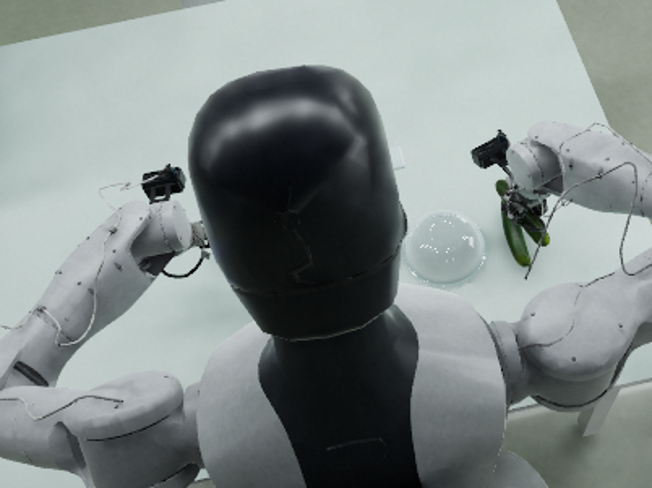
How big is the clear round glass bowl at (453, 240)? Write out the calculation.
True size ≈ 15.6 cm
Opposite edges: (416, 277), (473, 220)
Size in pixels = √((473 − 416)² + (277 − 220)²) = 81 px
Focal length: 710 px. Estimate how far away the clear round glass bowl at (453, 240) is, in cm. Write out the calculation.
Depth = focal length × true size / size in pixels = 710 × 15.6 / 81 = 136.7 cm
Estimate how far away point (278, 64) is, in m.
1.716
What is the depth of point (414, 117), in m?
1.605
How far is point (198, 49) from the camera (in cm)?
176.0
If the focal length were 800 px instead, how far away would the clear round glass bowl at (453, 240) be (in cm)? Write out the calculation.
Depth = focal length × true size / size in pixels = 800 × 15.6 / 81 = 154.1 cm
